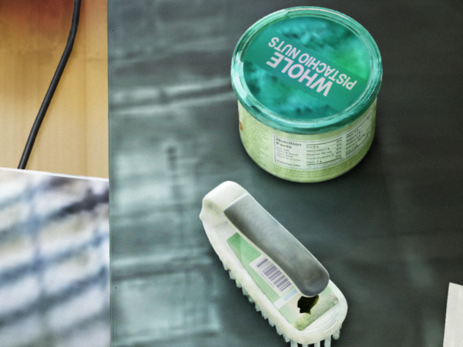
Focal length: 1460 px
please estimate depth for the teal lid near <313, 60>
[inches]

33.5

Work out how far the scrub brush near <251, 251> is from the camera's viewpoint. [inches]

32.5

Is the width of the teal lid near <313, 60> above 5 inches? True or false?

false

